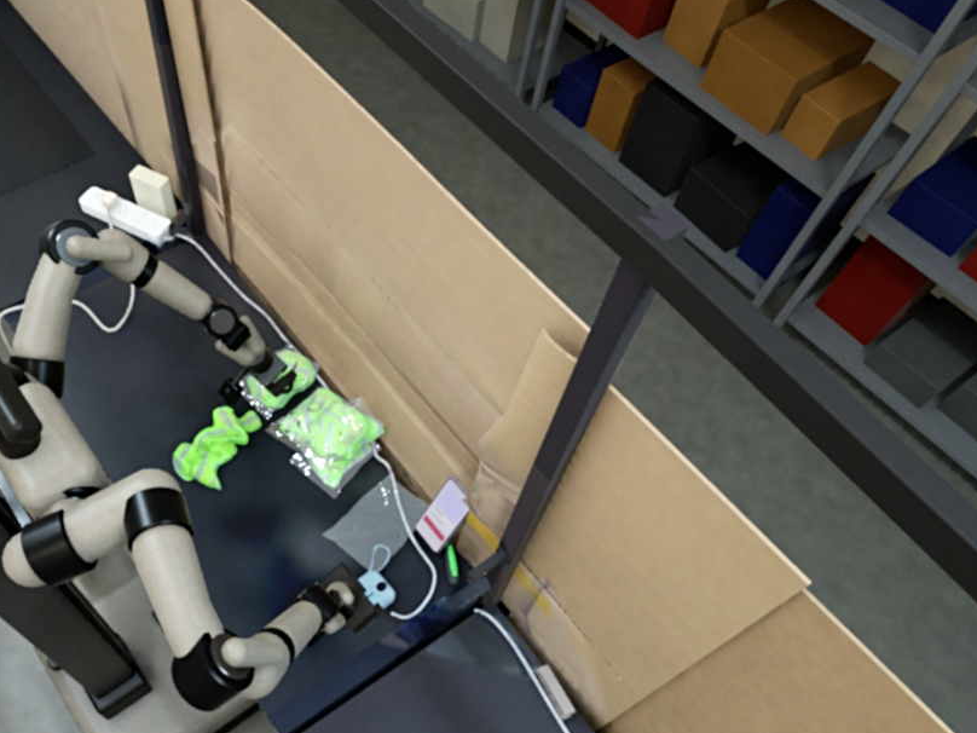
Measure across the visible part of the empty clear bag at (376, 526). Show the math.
Real span: about 18.4 cm
Edges: (348, 553), (412, 493)
Span in pixels = sqrt((412 - 348)^2 + (553 - 493)^2) = 88 px
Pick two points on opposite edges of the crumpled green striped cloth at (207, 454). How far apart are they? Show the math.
Real span: about 16.2 cm
Edges: (192, 478), (233, 414)
Span in pixels = sqrt((233 - 192)^2 + (478 - 414)^2) = 76 px
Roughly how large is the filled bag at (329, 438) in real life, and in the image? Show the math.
Real span: about 16.9 cm
Edges: (308, 456), (368, 406)
Span in pixels = sqrt((368 - 308)^2 + (456 - 406)^2) = 78 px
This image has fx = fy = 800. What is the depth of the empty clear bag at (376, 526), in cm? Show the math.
Depth = focal length * real span / span in pixels = 800 * 18.4 / 88 = 167.3 cm
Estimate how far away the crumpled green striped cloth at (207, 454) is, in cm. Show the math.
Depth = focal length * real span / span in pixels = 800 * 16.2 / 76 = 170.5 cm
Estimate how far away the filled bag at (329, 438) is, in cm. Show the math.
Depth = focal length * real span / span in pixels = 800 * 16.9 / 78 = 173.3 cm
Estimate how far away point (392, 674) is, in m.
1.465
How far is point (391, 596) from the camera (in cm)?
150.9
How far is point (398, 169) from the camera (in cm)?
115.1
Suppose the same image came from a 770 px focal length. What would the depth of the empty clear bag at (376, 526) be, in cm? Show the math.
Depth = focal length * real span / span in pixels = 770 * 18.4 / 88 = 161.0 cm
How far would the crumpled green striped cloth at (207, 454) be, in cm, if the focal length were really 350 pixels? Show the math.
Depth = focal length * real span / span in pixels = 350 * 16.2 / 76 = 74.6 cm
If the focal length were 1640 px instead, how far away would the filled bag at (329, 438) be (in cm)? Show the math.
Depth = focal length * real span / span in pixels = 1640 * 16.9 / 78 = 355.3 cm
